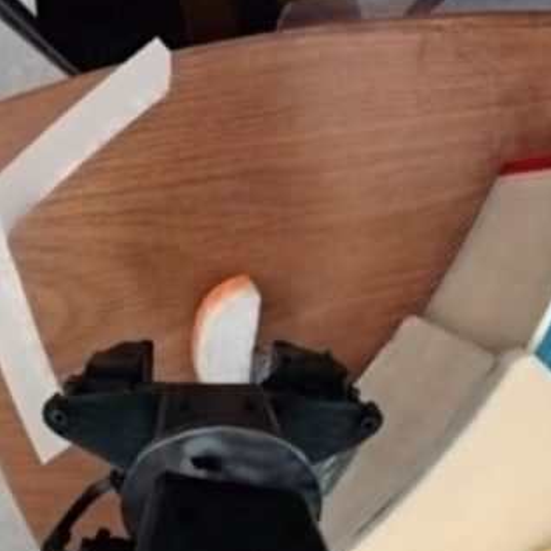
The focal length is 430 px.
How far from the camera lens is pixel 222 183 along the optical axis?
0.663 ft

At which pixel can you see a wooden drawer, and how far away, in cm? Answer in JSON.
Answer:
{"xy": [513, 231], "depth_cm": 18.1}

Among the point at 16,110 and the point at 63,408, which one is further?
the point at 16,110

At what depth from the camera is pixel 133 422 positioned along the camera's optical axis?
0.368 ft

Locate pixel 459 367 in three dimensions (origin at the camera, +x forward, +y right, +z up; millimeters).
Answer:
(158, 73, -38)

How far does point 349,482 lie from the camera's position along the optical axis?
0.552ft

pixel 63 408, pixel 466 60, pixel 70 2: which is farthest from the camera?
pixel 70 2

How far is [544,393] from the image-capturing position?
12.5 centimetres

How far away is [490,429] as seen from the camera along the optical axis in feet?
0.41

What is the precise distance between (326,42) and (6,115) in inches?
6.97

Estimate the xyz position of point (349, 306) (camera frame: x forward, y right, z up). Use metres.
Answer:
(0.218, 0.038, -0.016)

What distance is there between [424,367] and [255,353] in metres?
0.08

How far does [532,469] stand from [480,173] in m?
0.16

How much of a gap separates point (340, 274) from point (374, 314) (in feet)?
0.09

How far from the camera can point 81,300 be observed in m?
0.20

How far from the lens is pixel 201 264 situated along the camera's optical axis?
0.679ft

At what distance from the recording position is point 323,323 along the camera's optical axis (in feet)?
0.72

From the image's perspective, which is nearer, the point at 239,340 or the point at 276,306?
the point at 239,340
